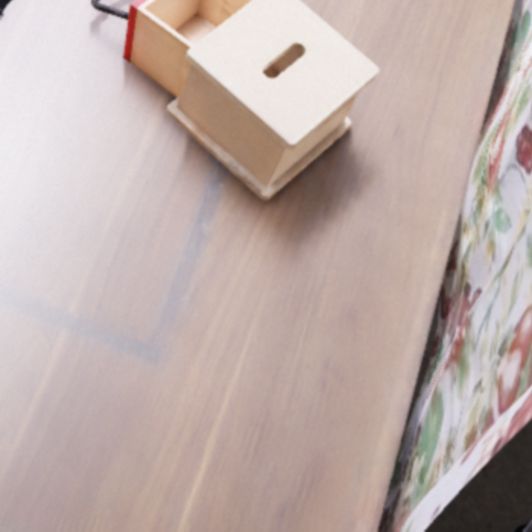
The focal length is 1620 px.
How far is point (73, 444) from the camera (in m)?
1.53
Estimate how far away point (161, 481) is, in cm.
152.8
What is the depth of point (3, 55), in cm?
176.3
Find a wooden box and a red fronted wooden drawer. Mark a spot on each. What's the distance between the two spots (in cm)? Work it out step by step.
Wooden box: pixel (260, 99), depth ≈ 165.6 cm
Red fronted wooden drawer: pixel (204, 5), depth ≈ 182.3 cm
Offset in the image plane ≈ 11.8 cm
Depth offset = 182.3 - 165.6 = 16.7 cm
Distance = √(offset in the image plane² + depth offset²) = √(11.8² + 16.7²) = 20.4 cm
